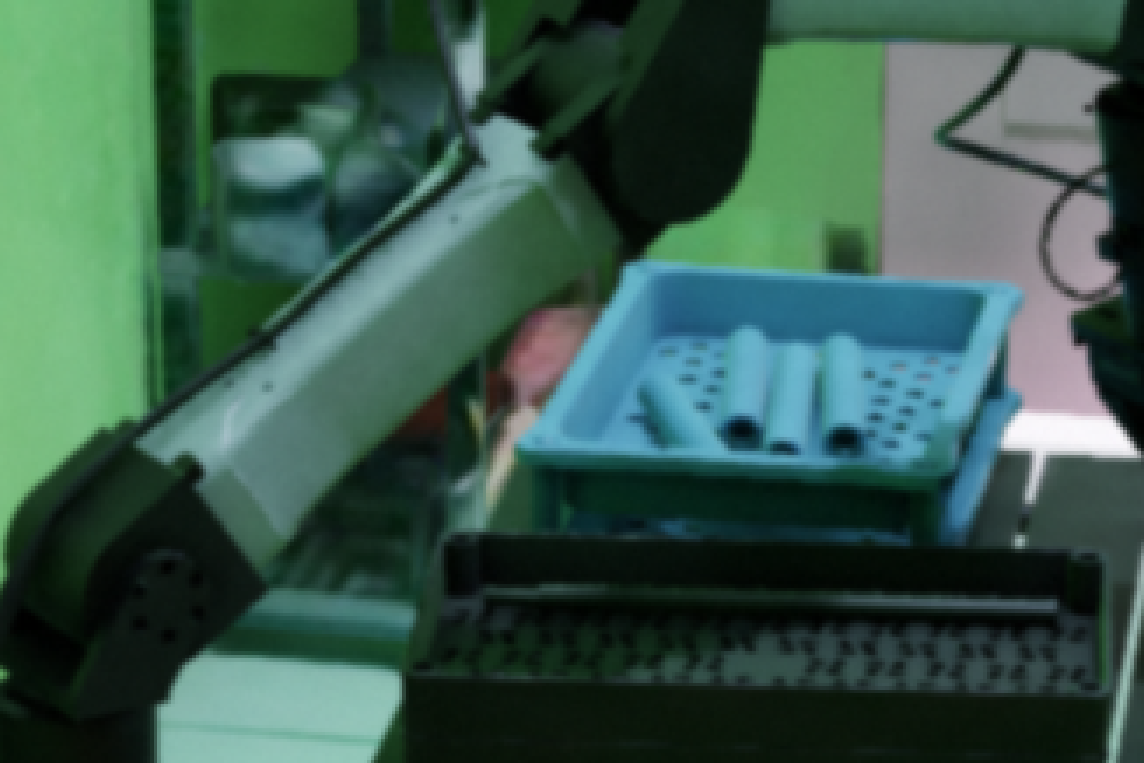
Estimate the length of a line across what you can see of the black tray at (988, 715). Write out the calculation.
True span ≈ 28.8 cm
Edges: (409, 632), (1112, 653)
Span in the image = √((1112 - 409)² + (653 - 632)²) = 703 px
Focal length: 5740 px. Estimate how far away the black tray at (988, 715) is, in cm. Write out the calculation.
Depth = focal length × true span / span in the image = 5740 × 28.8 / 703 = 235.2 cm
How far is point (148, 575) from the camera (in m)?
2.114
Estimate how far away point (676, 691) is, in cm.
224.5
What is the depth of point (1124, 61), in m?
2.309
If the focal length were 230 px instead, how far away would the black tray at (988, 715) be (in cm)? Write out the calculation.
Depth = focal length × true span / span in the image = 230 × 28.8 / 703 = 9.4 cm
